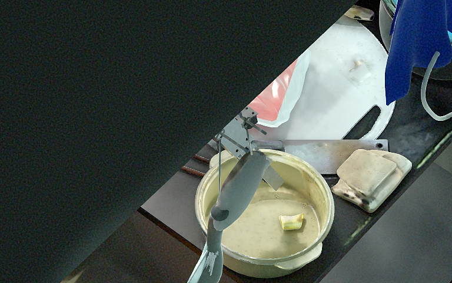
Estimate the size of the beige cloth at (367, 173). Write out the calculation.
Real span ≈ 8.9 cm
Edge pixels: (348, 158), (391, 192)
Span in pixels = √((391 − 348)² + (192 − 158)²) = 55 px
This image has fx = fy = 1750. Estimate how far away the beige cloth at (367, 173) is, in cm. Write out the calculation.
Depth = focal length × real span / span in pixels = 1750 × 8.9 / 55 = 283.2 cm
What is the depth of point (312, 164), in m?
2.866
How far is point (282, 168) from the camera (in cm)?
281.6
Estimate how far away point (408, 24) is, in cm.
259.6
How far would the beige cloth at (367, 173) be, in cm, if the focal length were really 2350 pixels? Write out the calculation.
Depth = focal length × real span / span in pixels = 2350 × 8.9 / 55 = 380.3 cm
